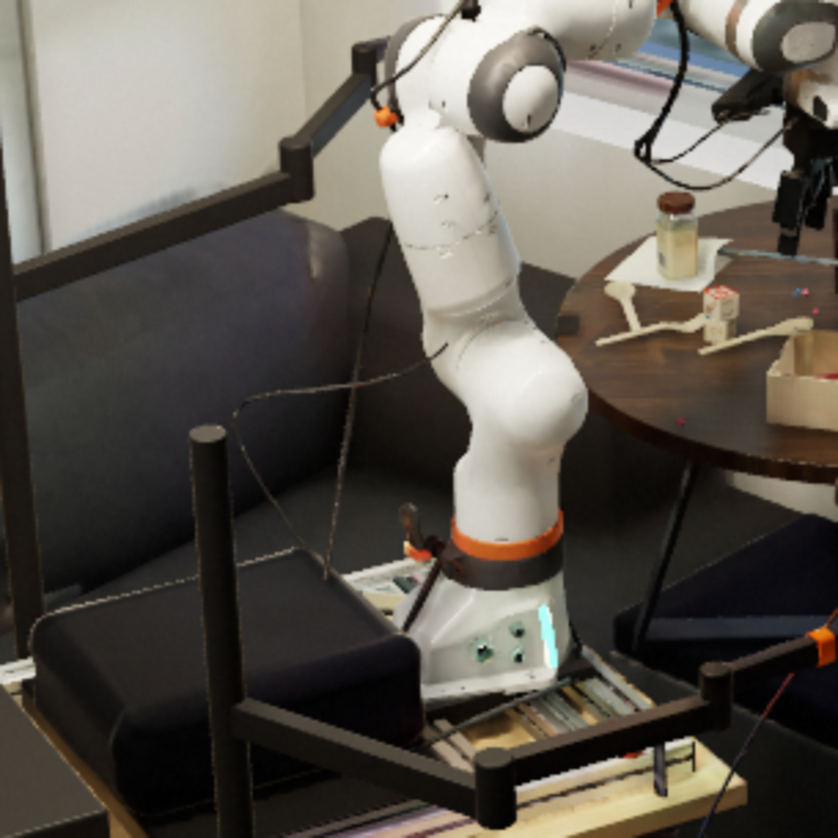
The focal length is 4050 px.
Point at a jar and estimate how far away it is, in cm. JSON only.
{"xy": [677, 262], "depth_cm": 493.8}
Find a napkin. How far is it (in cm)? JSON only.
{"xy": [630, 270], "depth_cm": 499.0}
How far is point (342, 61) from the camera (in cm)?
629.1
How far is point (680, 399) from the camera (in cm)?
465.8
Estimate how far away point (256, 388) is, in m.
5.88
